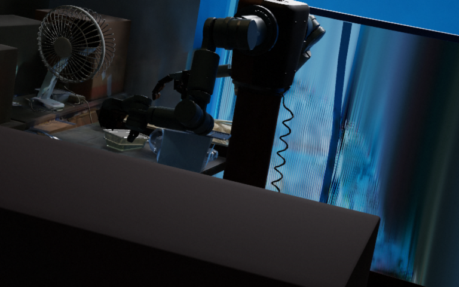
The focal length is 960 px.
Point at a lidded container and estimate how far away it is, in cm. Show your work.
Position in the image: (120, 140)
Opposite edges: (105, 137), (145, 144)
Span in the image = sqrt((145 - 105)^2 + (144 - 137)^2) = 41 px
Real span: about 14.6 cm
Distance from the camera = focal length * real span / span in the image = 960 * 14.6 / 41 = 341.9 cm
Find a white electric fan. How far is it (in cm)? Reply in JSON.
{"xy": [80, 30], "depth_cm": 358.5}
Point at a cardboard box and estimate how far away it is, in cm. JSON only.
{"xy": [60, 125], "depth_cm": 361.4}
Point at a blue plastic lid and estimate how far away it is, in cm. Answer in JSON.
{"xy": [217, 134], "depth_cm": 331.4}
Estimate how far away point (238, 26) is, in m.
2.910
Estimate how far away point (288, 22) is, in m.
3.185
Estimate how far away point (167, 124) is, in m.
2.996
